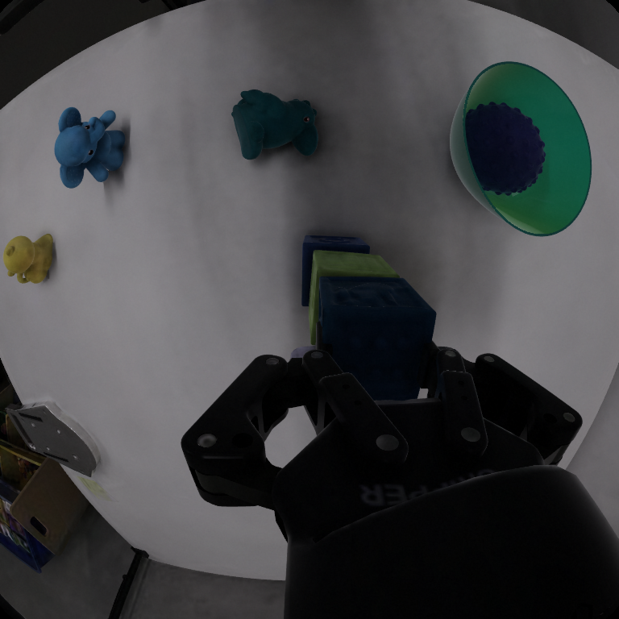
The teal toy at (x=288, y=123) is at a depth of 206mm.
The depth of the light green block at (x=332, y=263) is 196mm.
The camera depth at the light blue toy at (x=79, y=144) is 169mm.
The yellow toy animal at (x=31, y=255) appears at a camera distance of 232mm.
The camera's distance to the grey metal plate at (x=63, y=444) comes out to 390mm.
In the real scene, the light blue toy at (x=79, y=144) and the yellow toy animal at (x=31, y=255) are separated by 163mm, point to point.
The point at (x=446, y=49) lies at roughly 200mm from the camera.
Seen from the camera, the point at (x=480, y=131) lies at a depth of 176mm.
